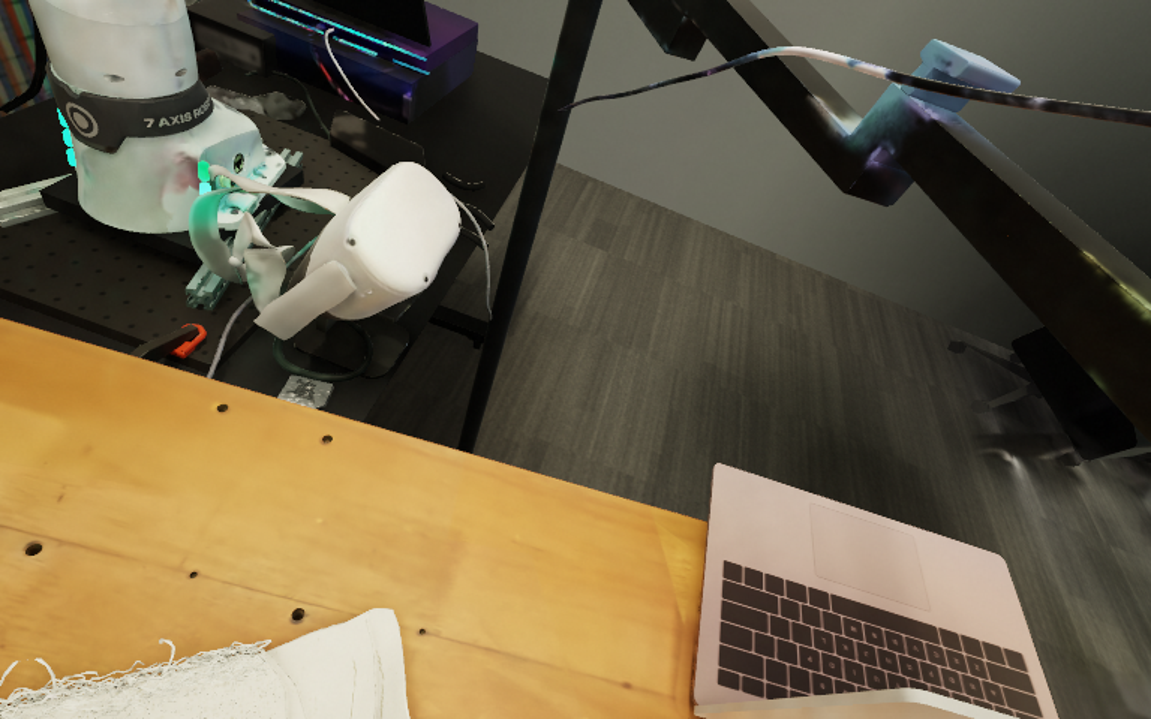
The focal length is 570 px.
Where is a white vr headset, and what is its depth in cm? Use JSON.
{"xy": [393, 232], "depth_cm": 49.1}
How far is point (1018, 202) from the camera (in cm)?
21.0
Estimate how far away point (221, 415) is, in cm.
43.1
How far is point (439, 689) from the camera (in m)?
0.35
